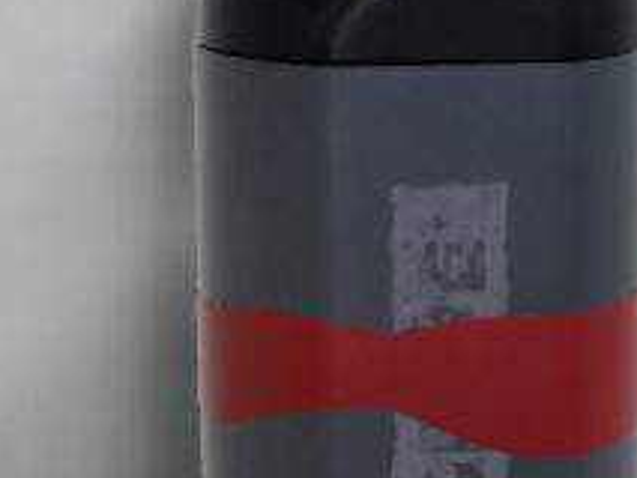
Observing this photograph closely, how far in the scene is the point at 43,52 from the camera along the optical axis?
161 millimetres

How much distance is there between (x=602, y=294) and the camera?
5.41 inches

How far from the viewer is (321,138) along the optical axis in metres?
0.132

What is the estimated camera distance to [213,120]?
0.140 metres

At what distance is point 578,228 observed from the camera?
0.135m

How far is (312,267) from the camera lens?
0.134 meters

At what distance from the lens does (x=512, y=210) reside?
13.4 cm

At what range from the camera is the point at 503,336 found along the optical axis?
135 mm

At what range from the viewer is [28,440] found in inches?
6.63
